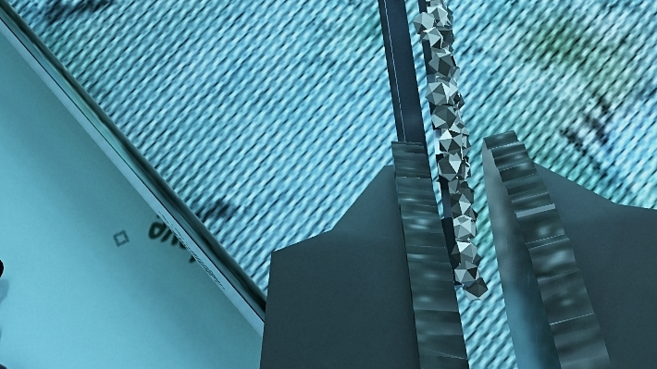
Please identify which of the silver rhinestone hair pin at pixel (445,69) and pixel (60,339) is nearest the camera.
Looks like the silver rhinestone hair pin at pixel (445,69).
What distance is pixel (65,306) from the camera at?
22.4 centimetres, roughly.
depth of pixel (363,308)
Estimated at 9.2 centimetres.
